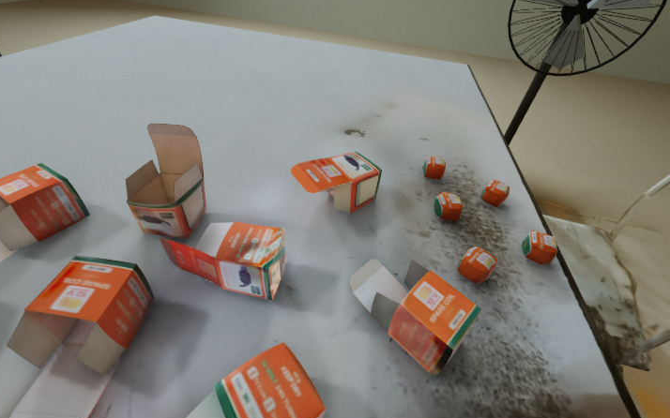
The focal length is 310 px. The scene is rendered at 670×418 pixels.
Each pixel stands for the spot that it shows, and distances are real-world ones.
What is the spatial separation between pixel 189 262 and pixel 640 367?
2.863 ft

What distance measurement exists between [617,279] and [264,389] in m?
0.971

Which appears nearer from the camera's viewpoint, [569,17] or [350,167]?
[350,167]

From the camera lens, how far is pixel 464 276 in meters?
0.323

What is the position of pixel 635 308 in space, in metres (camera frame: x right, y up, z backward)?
(0.707, -0.236, -0.722)

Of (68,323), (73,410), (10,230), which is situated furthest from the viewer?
(10,230)

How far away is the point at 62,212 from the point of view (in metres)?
0.315

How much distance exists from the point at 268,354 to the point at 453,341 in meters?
0.131

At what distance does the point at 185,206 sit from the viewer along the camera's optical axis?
0.310m

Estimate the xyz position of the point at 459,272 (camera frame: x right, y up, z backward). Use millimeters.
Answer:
(133, -68, -328)

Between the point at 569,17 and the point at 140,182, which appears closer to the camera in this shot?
the point at 140,182

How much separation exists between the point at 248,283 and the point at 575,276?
33.70 inches

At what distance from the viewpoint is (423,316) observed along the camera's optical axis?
9.12 inches

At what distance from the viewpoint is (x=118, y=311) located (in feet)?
0.738

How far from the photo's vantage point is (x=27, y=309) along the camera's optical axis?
0.204 m

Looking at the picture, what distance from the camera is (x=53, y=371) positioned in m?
0.218

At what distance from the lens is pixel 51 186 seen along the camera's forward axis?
29.9cm
